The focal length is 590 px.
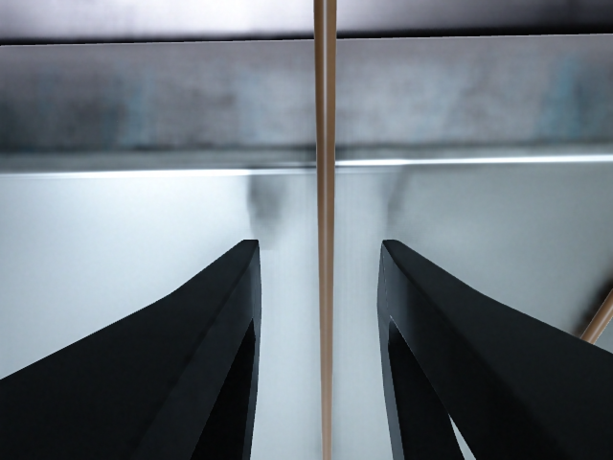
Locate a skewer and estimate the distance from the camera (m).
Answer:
[326, 288], 0.115 m

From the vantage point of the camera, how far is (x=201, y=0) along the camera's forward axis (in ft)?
0.41

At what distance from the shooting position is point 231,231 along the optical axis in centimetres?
10.9

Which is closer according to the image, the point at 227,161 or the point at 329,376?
the point at 227,161

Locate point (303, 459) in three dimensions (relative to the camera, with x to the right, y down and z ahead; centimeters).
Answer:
(-0.1, 7.1, 18.4)

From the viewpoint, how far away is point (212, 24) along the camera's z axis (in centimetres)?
13.0

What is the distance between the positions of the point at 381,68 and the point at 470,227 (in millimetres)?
35

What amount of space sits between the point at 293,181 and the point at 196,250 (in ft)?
0.08

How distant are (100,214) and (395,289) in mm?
54

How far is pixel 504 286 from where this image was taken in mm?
121

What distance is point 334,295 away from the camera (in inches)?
4.84

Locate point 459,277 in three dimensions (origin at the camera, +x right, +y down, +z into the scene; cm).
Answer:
(3.1, 0.9, 11.9)

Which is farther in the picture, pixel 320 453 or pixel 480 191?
pixel 320 453

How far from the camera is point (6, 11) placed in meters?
0.13

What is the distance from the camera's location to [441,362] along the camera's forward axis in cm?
6.3

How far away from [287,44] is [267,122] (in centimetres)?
2.6

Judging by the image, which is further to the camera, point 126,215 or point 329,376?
point 329,376

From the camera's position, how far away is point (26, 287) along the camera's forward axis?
120 mm
